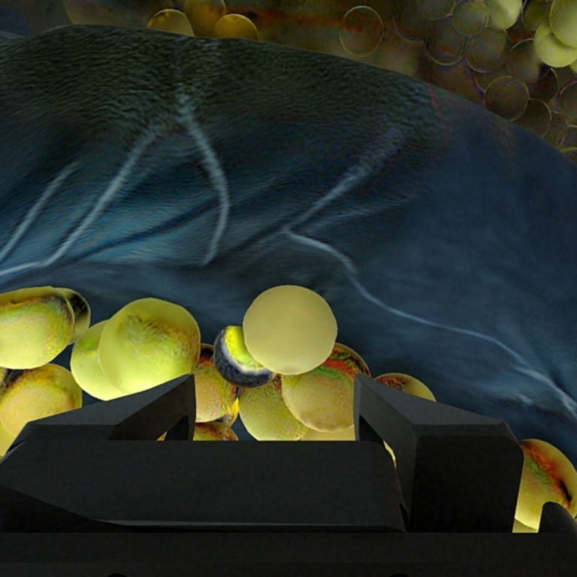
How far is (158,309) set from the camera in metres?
0.224

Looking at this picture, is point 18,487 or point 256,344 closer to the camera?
point 18,487

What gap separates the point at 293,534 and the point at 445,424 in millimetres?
39

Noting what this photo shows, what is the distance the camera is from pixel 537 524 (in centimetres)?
24.2

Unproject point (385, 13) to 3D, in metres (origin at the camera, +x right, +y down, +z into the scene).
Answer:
(0.056, -0.158, 0.357)

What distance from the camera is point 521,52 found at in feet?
1.159

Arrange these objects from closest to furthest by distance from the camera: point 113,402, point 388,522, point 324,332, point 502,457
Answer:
point 388,522
point 502,457
point 113,402
point 324,332

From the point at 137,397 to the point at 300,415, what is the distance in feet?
0.314

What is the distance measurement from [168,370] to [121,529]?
122 mm

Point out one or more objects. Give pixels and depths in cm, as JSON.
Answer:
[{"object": "pale yellow fruit", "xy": [309, 326], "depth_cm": 19.8}]

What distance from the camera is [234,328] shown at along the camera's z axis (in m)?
0.241

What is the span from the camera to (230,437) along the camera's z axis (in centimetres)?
28.0

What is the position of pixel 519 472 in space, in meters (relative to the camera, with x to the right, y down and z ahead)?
(0.043, 0.035, 0.117)

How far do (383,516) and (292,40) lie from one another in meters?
0.345

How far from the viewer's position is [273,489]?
0.337ft

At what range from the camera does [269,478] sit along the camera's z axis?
0.346 feet

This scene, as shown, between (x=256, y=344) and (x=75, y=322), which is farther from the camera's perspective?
(x=75, y=322)

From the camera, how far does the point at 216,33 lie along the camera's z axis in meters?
0.350
